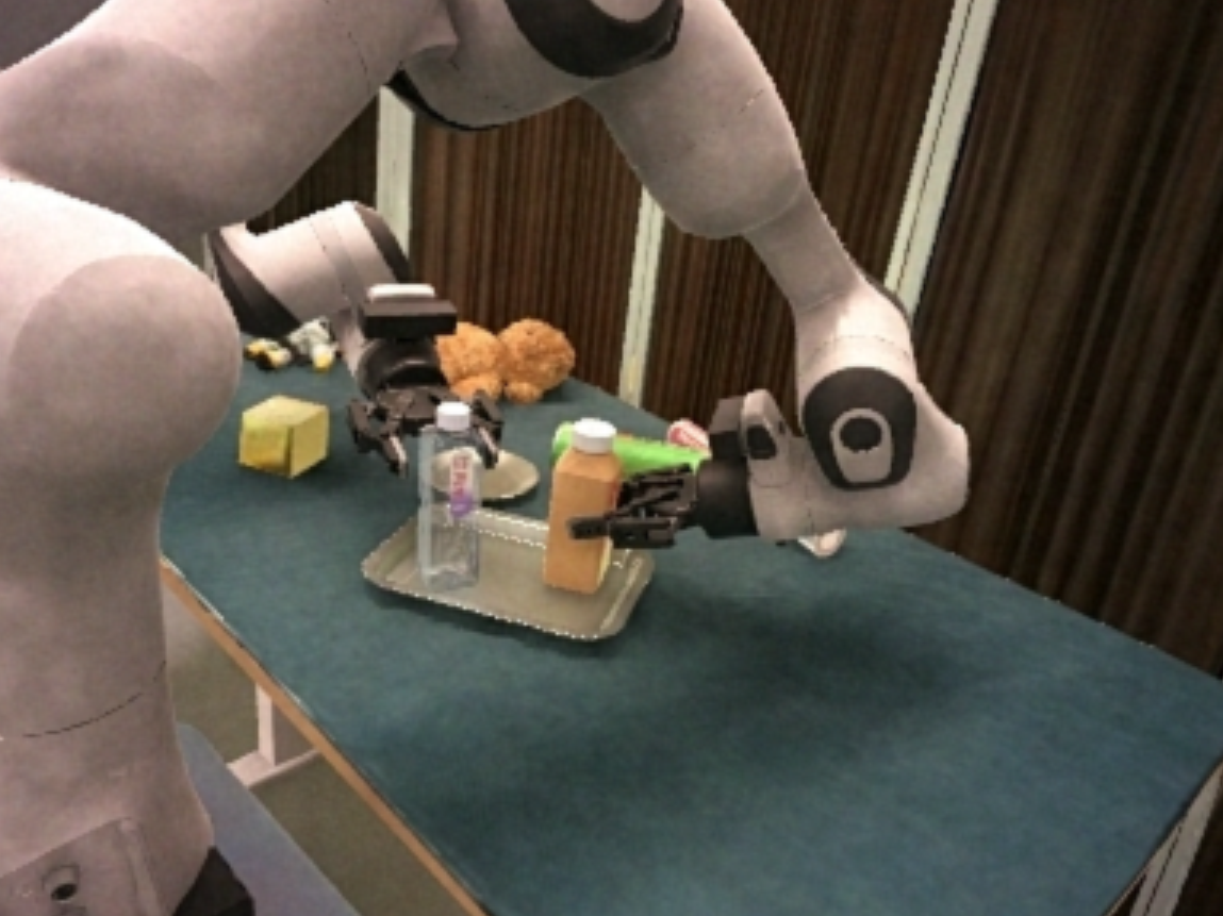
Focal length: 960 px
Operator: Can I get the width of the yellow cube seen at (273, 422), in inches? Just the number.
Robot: 3.5
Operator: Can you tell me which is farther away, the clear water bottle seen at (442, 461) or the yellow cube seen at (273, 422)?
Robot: yellow cube
